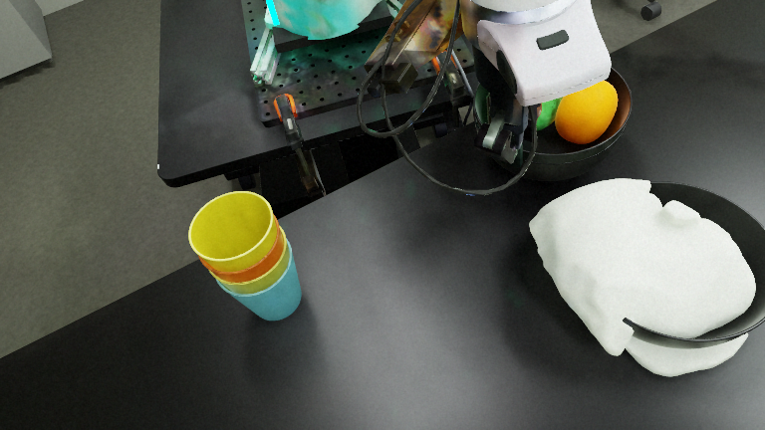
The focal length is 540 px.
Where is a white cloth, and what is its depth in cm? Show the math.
Position in the image: (645, 262)
Edges: (581, 187), (724, 361)
Span in the image = sqrt((724 - 581)^2 + (361 - 187)^2) = 225 px
Physical span ≈ 19.9 cm
Distance = focal length * physical span / span in the image = 540 * 19.9 / 225 = 47.8 cm
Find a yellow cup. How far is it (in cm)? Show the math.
Position in the image: (223, 224)
Edges: (204, 260), (265, 199)
Span in the image = sqrt((265 - 204)^2 + (260 - 199)^2) = 86 px
Physical span ≈ 7.7 cm
Distance = focal length * physical span / span in the image = 540 * 7.7 / 86 = 48.3 cm
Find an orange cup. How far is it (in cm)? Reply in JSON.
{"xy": [279, 247], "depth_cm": 50.6}
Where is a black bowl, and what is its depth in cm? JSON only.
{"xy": [539, 169], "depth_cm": 59.1}
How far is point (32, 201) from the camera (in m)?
1.81
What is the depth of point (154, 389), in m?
0.56
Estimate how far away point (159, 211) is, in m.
1.70
